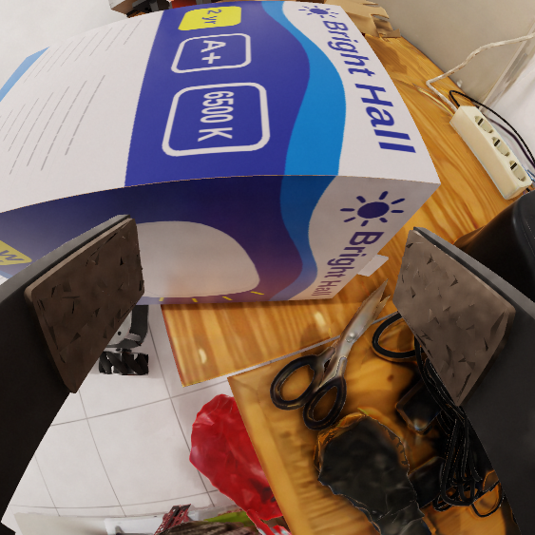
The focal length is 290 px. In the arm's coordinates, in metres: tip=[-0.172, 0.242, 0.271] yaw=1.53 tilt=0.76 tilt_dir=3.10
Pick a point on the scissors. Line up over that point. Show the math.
Scissors: at (365, 309)
Where the gripper would land: (263, 332)
Gap right in the image ≈ 0.091 m
Gap up in the image ≈ 0.021 m
Image right, in the arm's axes = (cos(yaw), sin(yaw)) = (cos(1.53), sin(1.53)) = (0.041, 0.999)
Image up, in the arm's axes = (-sin(yaw), cos(yaw)) = (-0.999, 0.041)
Move = gap right * image right + gap up * image up = 0.091 * (0.041, 0.999) + 0.021 * (-0.999, 0.041) = (-0.017, 0.092) m
Target = tip + move = (-0.172, 0.242) + (-0.017, 0.092) = (-0.189, 0.334) m
Length of the move = sqrt((-0.017)^2 + 0.092^2) = 0.094 m
Lined up before the move (within 0.02 m)? 0.094 >= 0.02, so no
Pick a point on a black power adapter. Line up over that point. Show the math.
Black power adapter: at (425, 396)
Where the gripper would land: (263, 332)
Gap right in the image ≈ 0.144 m
Gap up in the image ≈ -0.061 m
Image right, in the arm's axes = (cos(yaw), sin(yaw)) = (cos(1.53), sin(1.53)) = (0.041, 0.999)
Image up, in the arm's axes = (-sin(yaw), cos(yaw)) = (-0.999, 0.041)
Move = gap right * image right + gap up * image up = 0.144 * (0.041, 0.999) + (-0.061) * (-0.999, 0.041) = (0.067, 0.141) m
Target = tip + move = (-0.172, 0.242) + (0.067, 0.141) = (-0.105, 0.383) m
Length of the move = sqrt(0.067^2 + 0.141^2) = 0.156 m
Lined up before the move (within 0.02 m)? 0.156 >= 0.02, so no
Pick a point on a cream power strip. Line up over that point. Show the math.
Cream power strip: at (490, 153)
Where the gripper would land: (263, 332)
Gap right in the image ≈ 0.321 m
Gap up in the image ≈ 0.243 m
Image right, in the arm's axes = (cos(yaw), sin(yaw)) = (cos(1.53), sin(1.53)) = (0.041, 0.999)
Image up, in the arm's axes = (-sin(yaw), cos(yaw)) = (-0.999, 0.041)
Move = gap right * image right + gap up * image up = 0.321 * (0.041, 0.999) + 0.243 * (-0.999, 0.041) = (-0.230, 0.331) m
Target = tip + move = (-0.172, 0.242) + (-0.230, 0.331) = (-0.402, 0.573) m
Length of the move = sqrt((-0.230)^2 + 0.331^2) = 0.403 m
Lined up before the move (within 0.02 m)? 0.403 >= 0.02, so no
